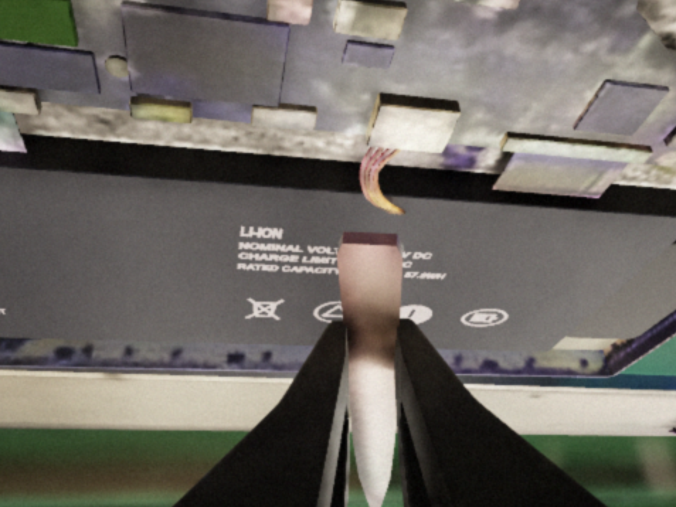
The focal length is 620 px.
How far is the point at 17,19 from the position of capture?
4.03 inches

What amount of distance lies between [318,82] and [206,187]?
0.035 metres

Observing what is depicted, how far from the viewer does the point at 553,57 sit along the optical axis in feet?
0.381

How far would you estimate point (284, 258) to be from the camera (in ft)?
0.533

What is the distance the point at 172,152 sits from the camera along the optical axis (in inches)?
5.40

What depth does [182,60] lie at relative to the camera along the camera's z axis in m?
0.111

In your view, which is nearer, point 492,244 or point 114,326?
point 492,244

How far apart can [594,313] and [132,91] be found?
0.158 meters

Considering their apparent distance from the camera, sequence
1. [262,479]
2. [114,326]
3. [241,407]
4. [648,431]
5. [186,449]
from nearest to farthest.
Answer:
1. [262,479]
2. [114,326]
3. [241,407]
4. [648,431]
5. [186,449]

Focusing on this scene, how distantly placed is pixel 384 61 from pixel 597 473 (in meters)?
0.604

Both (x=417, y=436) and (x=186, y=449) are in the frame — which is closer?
(x=417, y=436)

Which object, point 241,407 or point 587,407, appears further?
point 587,407

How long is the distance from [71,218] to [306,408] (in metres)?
0.090

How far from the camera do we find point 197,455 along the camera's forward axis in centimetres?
47.2

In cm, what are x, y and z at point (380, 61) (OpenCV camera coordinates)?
(0.8, -3.5, 11.4)

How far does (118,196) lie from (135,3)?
1.88 inches

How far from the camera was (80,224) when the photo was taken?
146 mm

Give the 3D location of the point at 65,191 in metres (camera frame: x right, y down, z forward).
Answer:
(-0.059, -0.013, 0.135)

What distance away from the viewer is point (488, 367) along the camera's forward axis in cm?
23.9

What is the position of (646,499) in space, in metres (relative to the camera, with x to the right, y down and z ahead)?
(0.372, 0.296, 0.746)

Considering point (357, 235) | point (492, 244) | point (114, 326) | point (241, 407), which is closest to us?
point (357, 235)

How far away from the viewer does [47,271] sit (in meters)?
0.162
